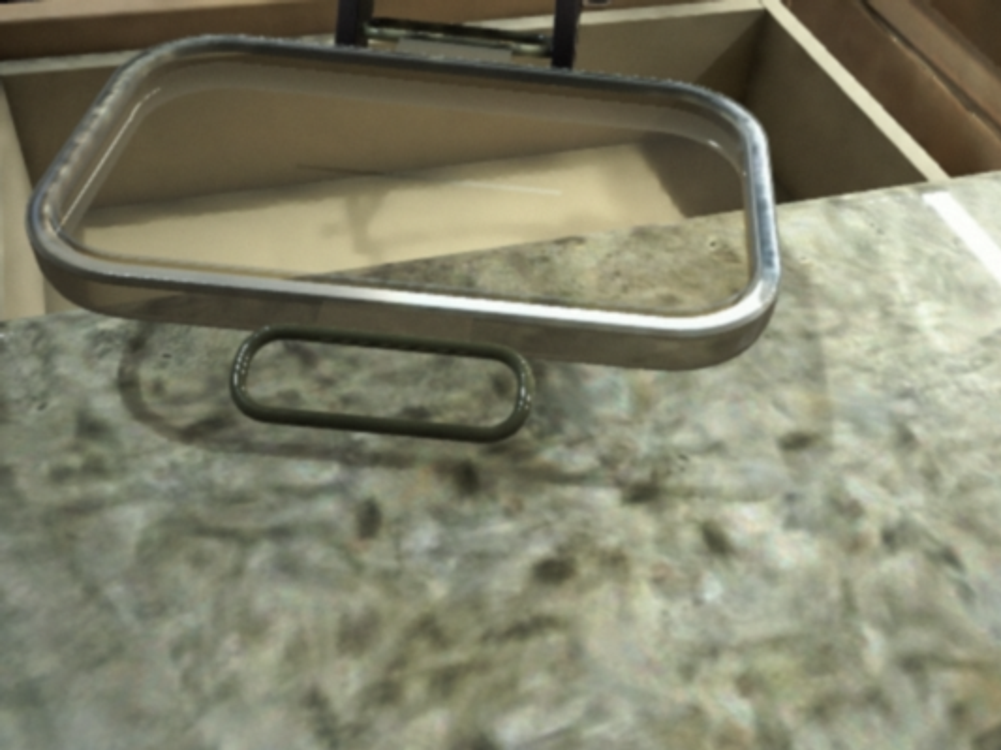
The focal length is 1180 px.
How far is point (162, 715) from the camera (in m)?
0.244
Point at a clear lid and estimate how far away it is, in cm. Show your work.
Pixel: (316, 254)
Edge pixels: (31, 193), (782, 263)
Size in pixels = sqrt((782 - 31)**2 + (263 - 193)**2) = 754 px
Actual size ~ 18.7 cm
Distance = focal length * actual size / size in pixels = 1180 * 18.7 / 754 = 29.3 cm
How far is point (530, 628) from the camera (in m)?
0.268
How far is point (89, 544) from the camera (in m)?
0.272
